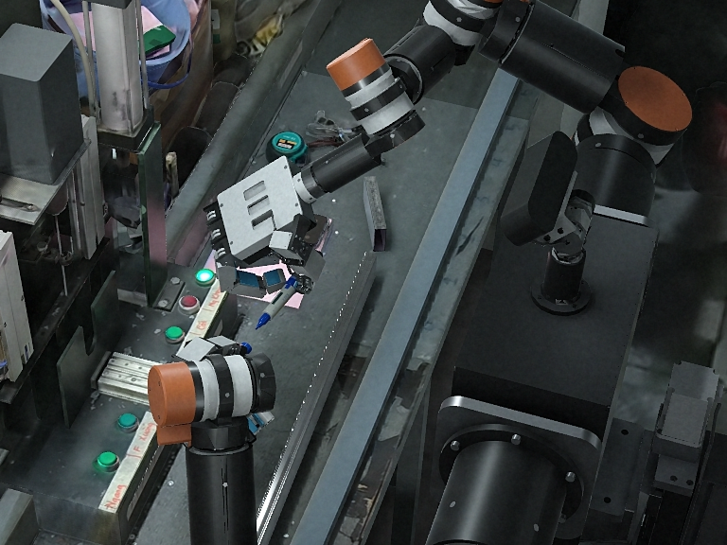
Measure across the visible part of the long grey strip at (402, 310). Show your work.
True size ~ 4.5 cm
Opposite edges: (393, 306), (421, 318)
Apparent size = sqrt((421 - 393)**2 + (318 - 306)**2) = 30 px
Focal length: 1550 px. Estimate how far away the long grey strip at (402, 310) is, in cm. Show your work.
Depth = focal length * true size / apparent size = 1550 * 4.5 / 30 = 232.5 cm
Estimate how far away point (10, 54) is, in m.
1.750
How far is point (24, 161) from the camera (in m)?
1.809
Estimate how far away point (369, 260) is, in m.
2.368
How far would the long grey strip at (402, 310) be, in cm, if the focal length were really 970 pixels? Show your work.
Depth = focal length * true size / apparent size = 970 * 4.5 / 30 = 145.5 cm
